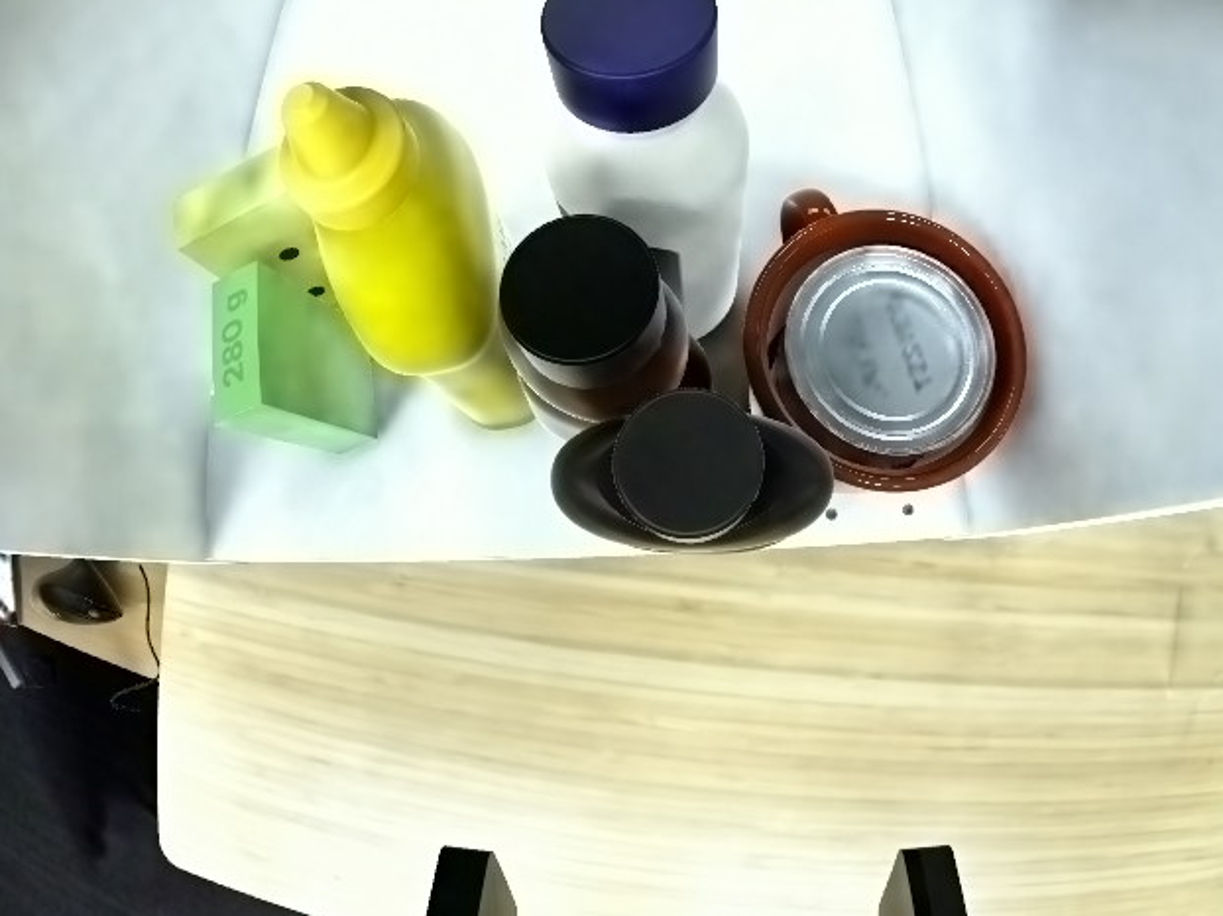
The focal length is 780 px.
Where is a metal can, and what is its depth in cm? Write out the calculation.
Position in the image: (887, 394)
Endpoints: (785, 324), (990, 392)
Apparent span = sqrt((990 - 785)^2 + (392 - 324)^2) = 216 px
Physical span ≈ 6.9 cm
Distance = focal length * physical span / apparent span = 780 * 6.9 / 216 = 24.9 cm
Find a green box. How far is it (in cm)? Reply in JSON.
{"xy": [286, 372], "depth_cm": 23.4}
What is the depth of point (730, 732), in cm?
32.9
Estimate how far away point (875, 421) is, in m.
0.236
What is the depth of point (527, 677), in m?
0.332
